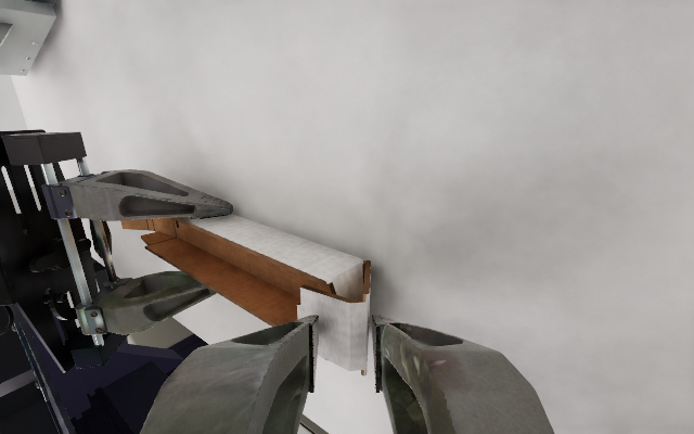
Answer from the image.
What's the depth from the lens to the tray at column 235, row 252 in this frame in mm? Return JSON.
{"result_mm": 219}
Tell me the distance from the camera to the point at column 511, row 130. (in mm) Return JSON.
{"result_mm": 101}
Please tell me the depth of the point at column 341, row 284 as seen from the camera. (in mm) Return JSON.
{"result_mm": 136}
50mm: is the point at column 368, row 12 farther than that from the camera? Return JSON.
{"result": true}
